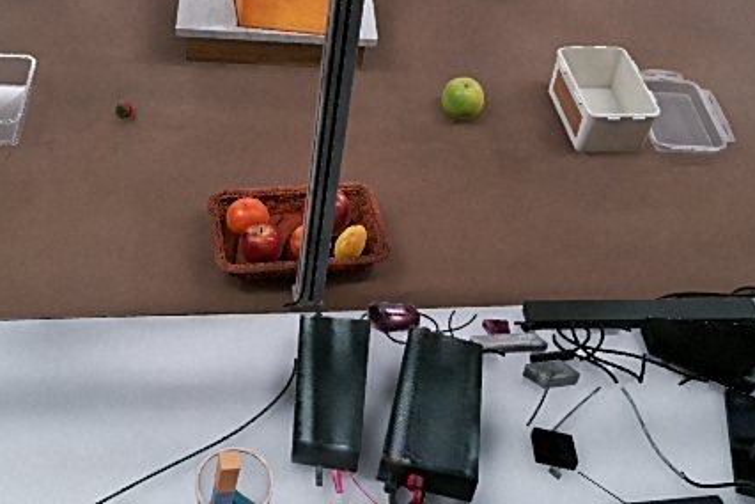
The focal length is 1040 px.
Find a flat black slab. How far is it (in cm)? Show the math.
Pixel: (700, 343)
Edges: (709, 379), (714, 323)
Size in the image = sqrt((714 - 709)^2 + (379 - 323)^2) = 56 px
Real size ≈ 9.6 cm
Depth = focal length * real size / size in the image = 1040 * 9.6 / 56 = 178.3 cm
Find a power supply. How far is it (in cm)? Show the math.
Pixel: (342, 378)
Edges: (294, 390), (364, 396)
Size in the image = sqrt((364 - 294)^2 + (396 - 390)^2) = 70 px
Real size ≈ 10.5 cm
Depth = focal length * real size / size in the image = 1040 * 10.5 / 70 = 156.0 cm
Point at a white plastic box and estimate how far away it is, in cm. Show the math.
Pixel: (587, 82)
Edges: (553, 100), (653, 97)
Size in the image = sqrt((653 - 553)^2 + (100 - 97)^2) = 100 px
Real size ≈ 20.2 cm
Depth = focal length * real size / size in the image = 1040 * 20.2 / 100 = 210.1 cm
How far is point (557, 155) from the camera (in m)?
2.072
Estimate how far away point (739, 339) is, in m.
1.707
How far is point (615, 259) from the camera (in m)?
1.868
